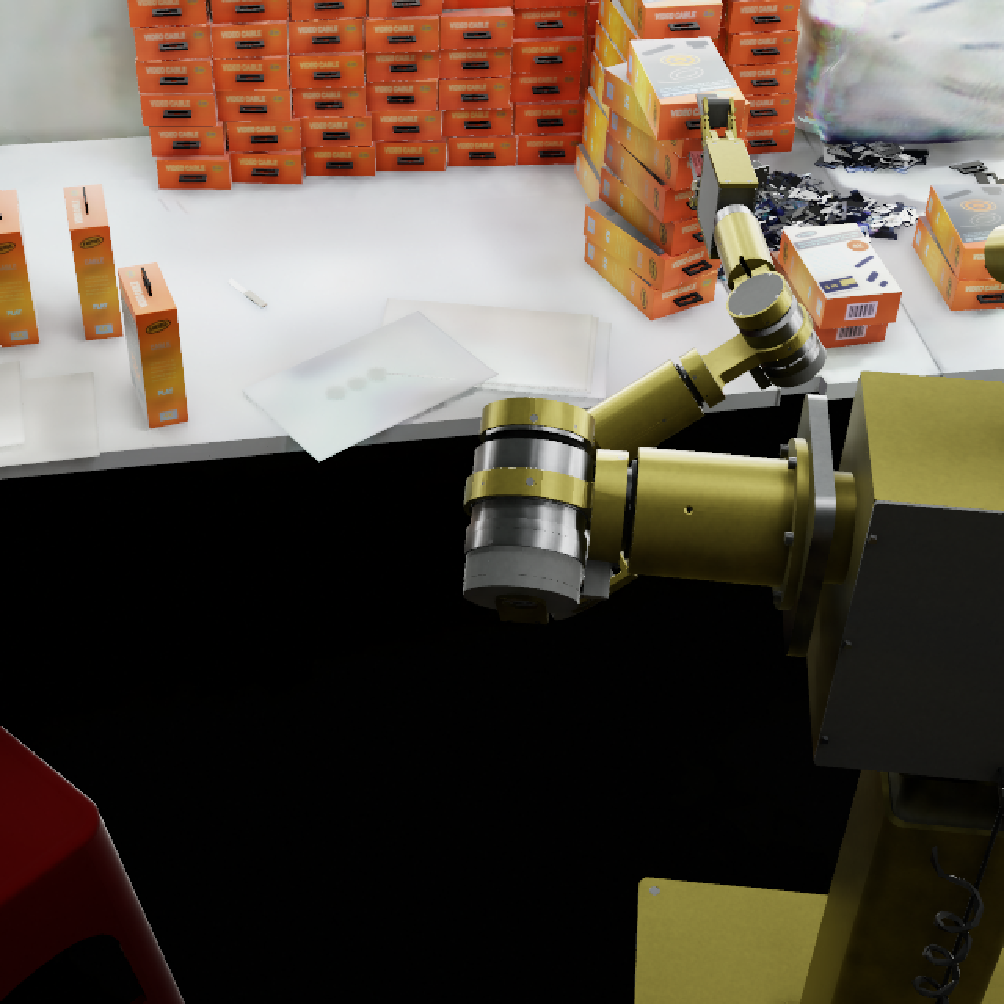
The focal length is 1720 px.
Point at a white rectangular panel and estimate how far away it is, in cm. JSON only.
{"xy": [347, 422], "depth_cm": 199.4}
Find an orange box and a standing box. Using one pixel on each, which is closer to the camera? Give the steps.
Orange box: at (691, 289), depth ≈ 218.0 cm
Standing box: at (154, 311), depth ≈ 187.9 cm
Comparison: 187.9 < 218.0
Closer: standing box
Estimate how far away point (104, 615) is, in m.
2.786
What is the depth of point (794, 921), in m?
2.051
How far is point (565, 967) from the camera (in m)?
2.314
